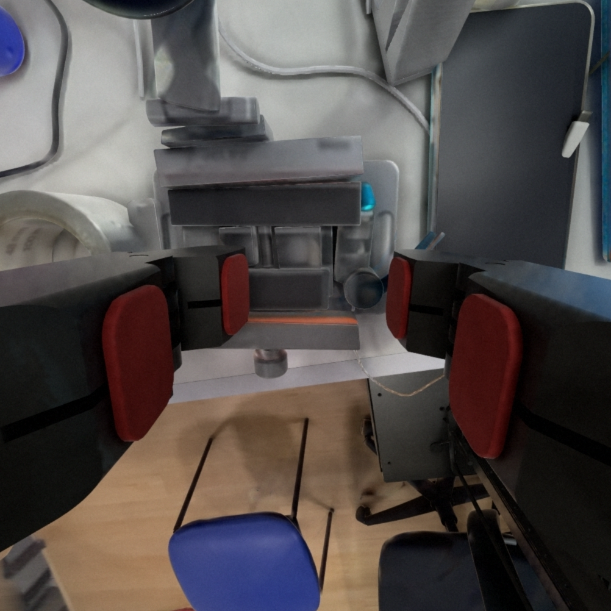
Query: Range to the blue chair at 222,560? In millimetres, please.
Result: 942 mm
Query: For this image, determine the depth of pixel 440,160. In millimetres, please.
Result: 197 mm
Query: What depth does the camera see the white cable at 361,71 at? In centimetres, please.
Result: 19.7 cm
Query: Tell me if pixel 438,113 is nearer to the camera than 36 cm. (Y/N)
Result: Y
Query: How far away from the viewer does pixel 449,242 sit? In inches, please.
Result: 8.2 in
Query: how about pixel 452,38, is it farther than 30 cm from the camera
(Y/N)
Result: N
